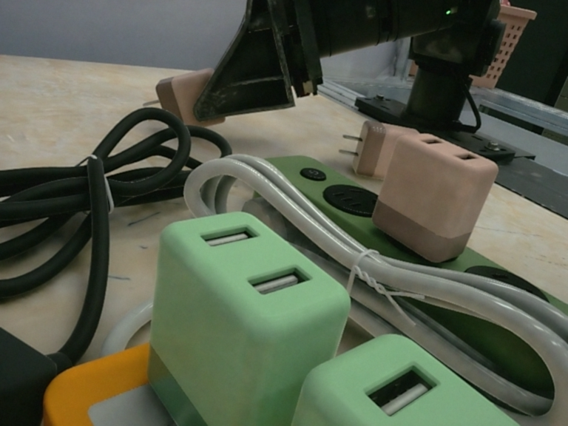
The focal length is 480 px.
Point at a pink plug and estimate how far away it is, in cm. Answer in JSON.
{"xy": [447, 205], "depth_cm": 20.1}
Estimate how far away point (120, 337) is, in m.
0.163
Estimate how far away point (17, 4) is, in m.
0.565
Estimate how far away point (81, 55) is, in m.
0.628
